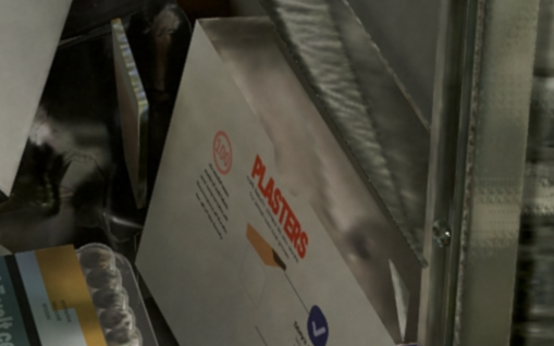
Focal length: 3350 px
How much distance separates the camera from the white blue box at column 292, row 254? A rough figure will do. Its depth is about 99 cm.
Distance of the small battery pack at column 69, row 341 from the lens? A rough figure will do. Looks like 100 cm.
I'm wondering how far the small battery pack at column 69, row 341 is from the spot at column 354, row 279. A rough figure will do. The distance is about 10 cm.
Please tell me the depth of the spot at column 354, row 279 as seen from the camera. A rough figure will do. 96 cm.
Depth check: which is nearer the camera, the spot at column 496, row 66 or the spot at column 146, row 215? The closer one is the spot at column 496, row 66.
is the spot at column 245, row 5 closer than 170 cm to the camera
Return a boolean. true
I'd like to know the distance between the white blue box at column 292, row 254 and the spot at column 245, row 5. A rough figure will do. That's roughly 14 cm.
